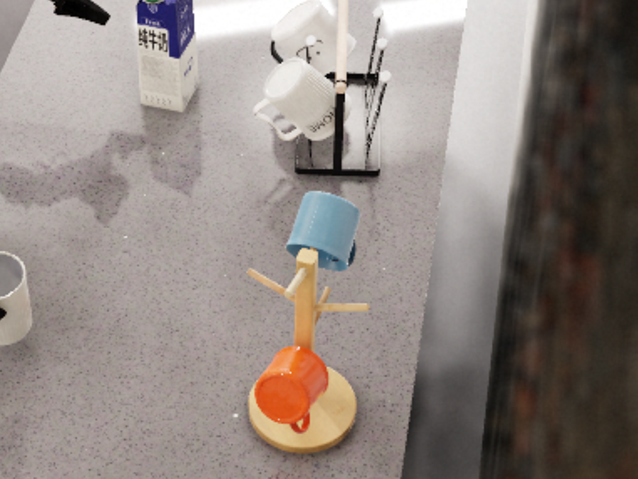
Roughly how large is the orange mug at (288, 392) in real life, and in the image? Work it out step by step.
Physical size: about 9.3 cm
Edge pixels: (274, 421), (310, 350)
Apparent size = sqrt((310 - 274)^2 + (421 - 350)^2) = 80 px
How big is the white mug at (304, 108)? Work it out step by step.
Physical size: about 12.3 cm
Edge pixels: (267, 78), (334, 133)
Apparent size = sqrt((334 - 267)^2 + (133 - 78)^2) = 87 px
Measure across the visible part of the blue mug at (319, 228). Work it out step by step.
Physical size: about 7.1 cm
Edge pixels: (294, 219), (354, 241)
Apparent size = sqrt((354 - 294)^2 + (241 - 219)^2) = 64 px
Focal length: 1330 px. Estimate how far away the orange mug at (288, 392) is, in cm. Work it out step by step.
Distance from the camera = focal length * physical size / apparent size = 1330 * 9.3 / 80 = 154.6 cm
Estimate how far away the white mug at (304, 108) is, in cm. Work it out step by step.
Distance from the camera = focal length * physical size / apparent size = 1330 * 12.3 / 87 = 188.0 cm
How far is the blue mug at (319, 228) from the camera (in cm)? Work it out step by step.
Distance from the camera = focal length * physical size / apparent size = 1330 * 7.1 / 64 = 147.5 cm
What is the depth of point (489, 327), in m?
2.810
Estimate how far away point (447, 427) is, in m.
2.637
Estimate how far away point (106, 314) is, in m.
1.783
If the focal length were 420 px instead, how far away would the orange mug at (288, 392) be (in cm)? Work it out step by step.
Distance from the camera = focal length * physical size / apparent size = 420 * 9.3 / 80 = 48.8 cm
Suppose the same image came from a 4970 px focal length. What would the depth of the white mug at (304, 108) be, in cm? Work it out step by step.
Distance from the camera = focal length * physical size / apparent size = 4970 * 12.3 / 87 = 702.7 cm
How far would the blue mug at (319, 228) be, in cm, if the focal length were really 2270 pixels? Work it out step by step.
Distance from the camera = focal length * physical size / apparent size = 2270 * 7.1 / 64 = 251.8 cm
